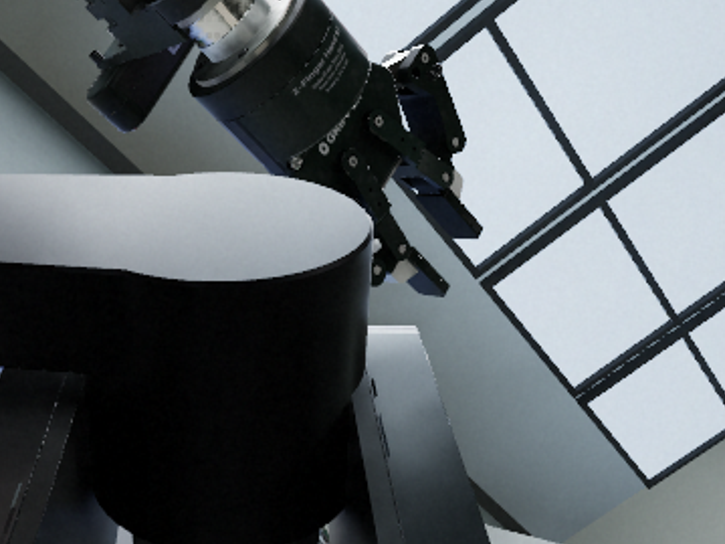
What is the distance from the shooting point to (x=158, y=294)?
5.7 centimetres

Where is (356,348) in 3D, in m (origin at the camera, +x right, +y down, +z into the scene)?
(0.000, 0.005, 0.066)

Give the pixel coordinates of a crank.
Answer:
(186,373)

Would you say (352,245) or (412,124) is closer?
(352,245)

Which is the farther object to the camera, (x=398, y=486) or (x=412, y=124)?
(x=412, y=124)

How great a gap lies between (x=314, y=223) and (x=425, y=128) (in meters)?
0.448

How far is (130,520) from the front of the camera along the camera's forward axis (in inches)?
2.61

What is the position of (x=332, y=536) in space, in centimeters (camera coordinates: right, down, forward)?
(-0.3, 2.4, 8.2)

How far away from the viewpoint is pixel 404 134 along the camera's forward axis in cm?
47.3

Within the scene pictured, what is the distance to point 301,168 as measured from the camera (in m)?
0.441

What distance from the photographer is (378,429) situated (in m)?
0.064

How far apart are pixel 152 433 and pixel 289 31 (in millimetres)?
358

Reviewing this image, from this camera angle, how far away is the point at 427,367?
0.235 feet

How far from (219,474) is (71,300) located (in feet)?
0.051

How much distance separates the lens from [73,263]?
5.8cm

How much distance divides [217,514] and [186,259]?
0.018 metres

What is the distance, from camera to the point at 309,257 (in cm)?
6.1
